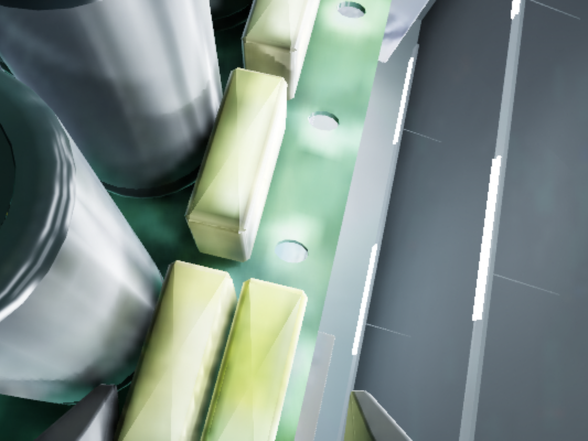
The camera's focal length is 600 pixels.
**How much distance separates the camera from the spot at x=130, y=190?**
12.7 cm

**How much distance separates the camera from the spot at x=212, y=204?**
10.9 cm

**How much distance separates the camera from the spot at x=31, y=110?**
6.5 cm

